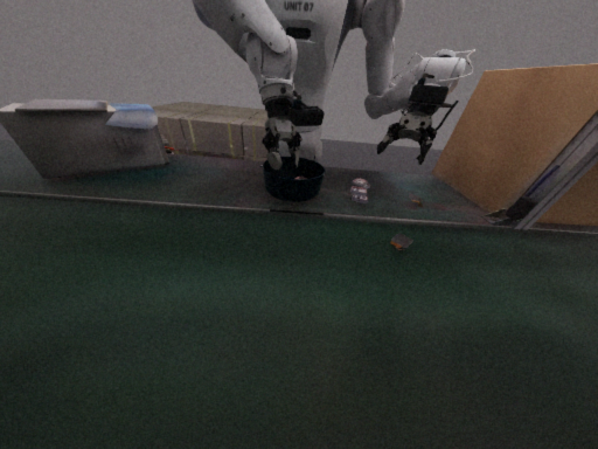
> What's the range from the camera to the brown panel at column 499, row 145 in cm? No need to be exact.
54
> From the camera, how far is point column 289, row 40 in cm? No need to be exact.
42
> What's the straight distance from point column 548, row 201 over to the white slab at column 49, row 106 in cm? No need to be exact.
122
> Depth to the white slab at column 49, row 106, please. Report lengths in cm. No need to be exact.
45
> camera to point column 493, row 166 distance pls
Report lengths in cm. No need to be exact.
56
